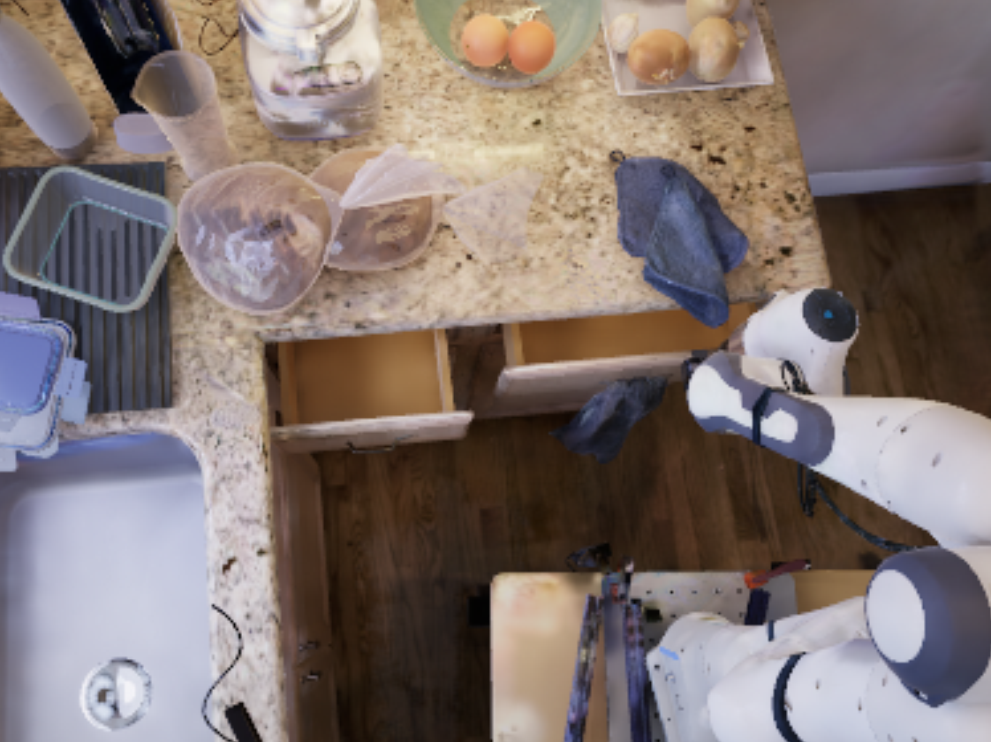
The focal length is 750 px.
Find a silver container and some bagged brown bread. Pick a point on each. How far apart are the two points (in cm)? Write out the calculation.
Silver container: at (298, 67), depth ~ 107.9 cm
Bagged brown bread: at (223, 229), depth ~ 103.6 cm
Difference across the image ~ 26.1 cm
Depth difference = 107.9 - 103.6 = 4.3 cm
Distance = sqrt(difference across the image**2 + depth difference**2) = sqrt(26.1**2 + 4.3**2) = 26.5 cm
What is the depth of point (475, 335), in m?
1.33
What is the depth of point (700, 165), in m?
1.24
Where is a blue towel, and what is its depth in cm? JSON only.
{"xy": [684, 279], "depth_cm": 115.5}
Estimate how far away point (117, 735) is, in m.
1.20
